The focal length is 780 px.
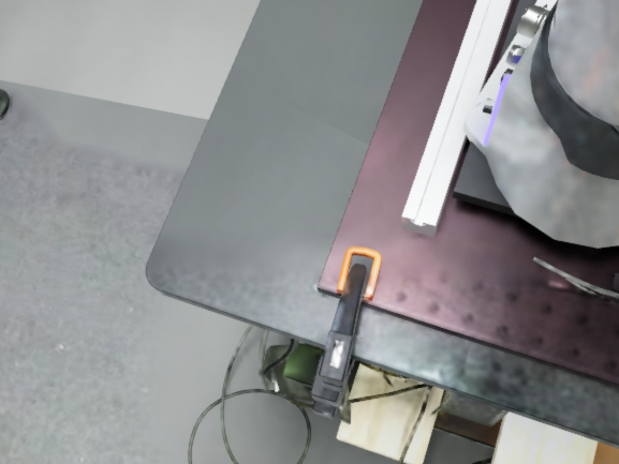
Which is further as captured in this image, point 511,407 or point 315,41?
point 315,41

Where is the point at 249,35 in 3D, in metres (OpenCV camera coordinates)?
(-0.054, -0.176, 0.697)

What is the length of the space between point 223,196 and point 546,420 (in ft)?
0.99

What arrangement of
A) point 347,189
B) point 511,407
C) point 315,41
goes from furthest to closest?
point 315,41, point 347,189, point 511,407

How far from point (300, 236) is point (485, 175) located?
0.495 feet

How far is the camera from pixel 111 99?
1594 mm

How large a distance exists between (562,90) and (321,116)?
25.6cm

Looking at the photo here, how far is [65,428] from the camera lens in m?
1.36

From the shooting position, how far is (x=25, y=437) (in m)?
1.36

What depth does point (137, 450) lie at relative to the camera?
133.8 centimetres

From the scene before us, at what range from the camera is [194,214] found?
64.1cm

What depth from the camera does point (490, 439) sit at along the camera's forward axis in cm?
120.3

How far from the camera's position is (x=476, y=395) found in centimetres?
56.6

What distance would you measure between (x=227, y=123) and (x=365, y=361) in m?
0.24

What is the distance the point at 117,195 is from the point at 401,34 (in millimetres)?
958

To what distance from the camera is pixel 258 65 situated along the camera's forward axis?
68.5cm

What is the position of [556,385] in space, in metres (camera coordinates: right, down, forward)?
(0.177, 0.110, 0.563)

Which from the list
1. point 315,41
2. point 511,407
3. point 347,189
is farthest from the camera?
point 315,41

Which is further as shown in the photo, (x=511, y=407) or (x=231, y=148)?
(x=231, y=148)

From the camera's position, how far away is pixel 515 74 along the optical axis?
50.7cm

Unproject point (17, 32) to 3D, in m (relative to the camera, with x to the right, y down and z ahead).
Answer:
(-0.638, -0.436, 1.676)

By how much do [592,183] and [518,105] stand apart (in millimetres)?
68
